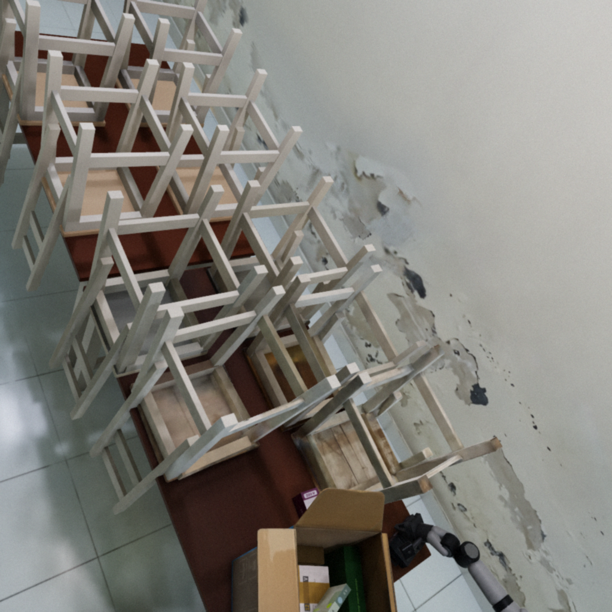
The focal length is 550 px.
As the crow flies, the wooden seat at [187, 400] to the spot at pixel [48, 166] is four feet.
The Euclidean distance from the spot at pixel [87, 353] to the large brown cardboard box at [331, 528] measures four feet.
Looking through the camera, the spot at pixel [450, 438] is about six feet away.
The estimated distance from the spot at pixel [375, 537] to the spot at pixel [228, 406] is two feet.
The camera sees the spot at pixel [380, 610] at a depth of four feet.
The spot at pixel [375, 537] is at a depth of five feet.
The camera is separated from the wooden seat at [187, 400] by five feet.
